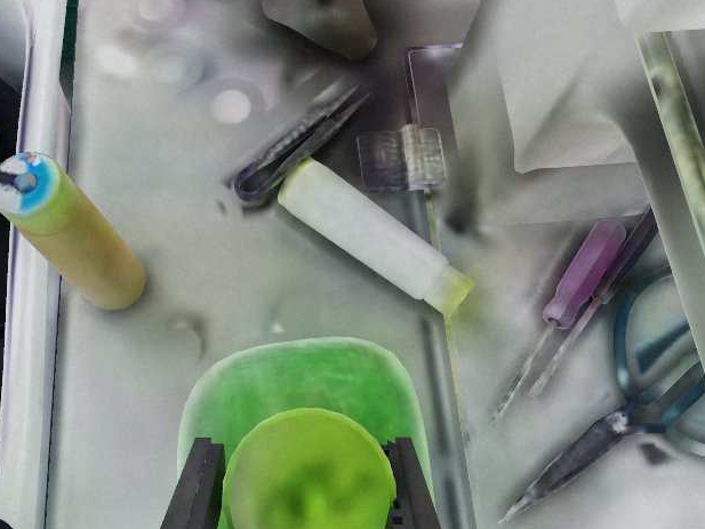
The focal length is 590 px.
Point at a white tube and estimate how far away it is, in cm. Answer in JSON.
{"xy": [394, 248], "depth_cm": 33.5}
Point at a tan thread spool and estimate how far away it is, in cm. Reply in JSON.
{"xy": [58, 213], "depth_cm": 25.0}
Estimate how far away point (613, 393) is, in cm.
33.9
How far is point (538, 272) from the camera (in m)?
0.364
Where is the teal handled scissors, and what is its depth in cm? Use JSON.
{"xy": [558, 470], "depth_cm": 31.8}
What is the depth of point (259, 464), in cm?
11.6
